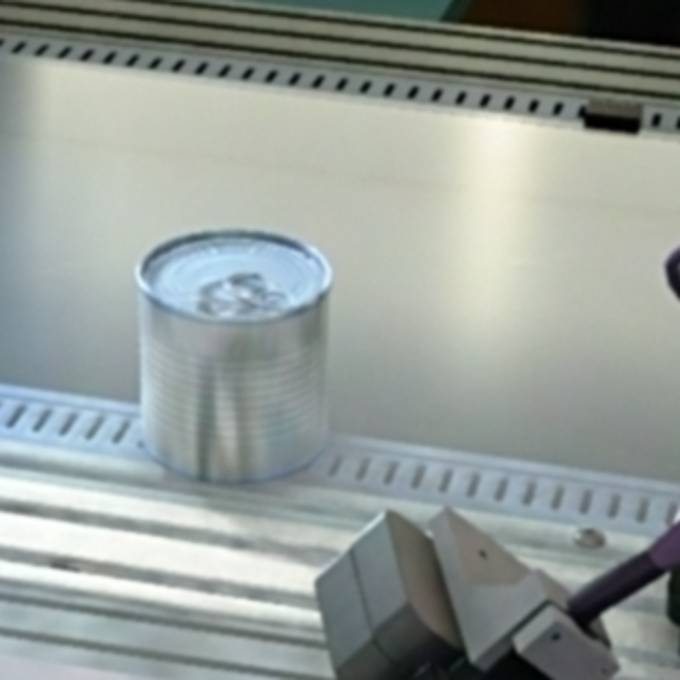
Depth to point x=101, y=559, please.
Options: 1791 millimeters | 835 millimeters
-> 835 millimeters
How far is it from the silver can @ x=251, y=308 over to point x=546, y=584?
Options: 848 millimeters | 420 millimeters
-> 420 millimeters
By how much does the camera's distance to point x=486, y=63 exceed its distance to point x=674, y=281?
Options: 439 millimeters | 685 millimeters
-> 439 millimeters
Is point x=396, y=86 or is the silver can @ x=251, y=308 the farther one from the camera?
Options: point x=396, y=86 | the silver can @ x=251, y=308
-> point x=396, y=86
distance camera point x=163, y=595
Options: 1428 millimeters | 815 millimeters
-> 815 millimeters
From where this photo was taken, how far away is point x=546, y=584?
Options: 723 millimeters | 439 millimeters
-> 439 millimeters
What is the Euclidean distance between point x=163, y=595 and point x=396, y=86?
Options: 340 millimeters | 498 millimeters
-> 498 millimeters
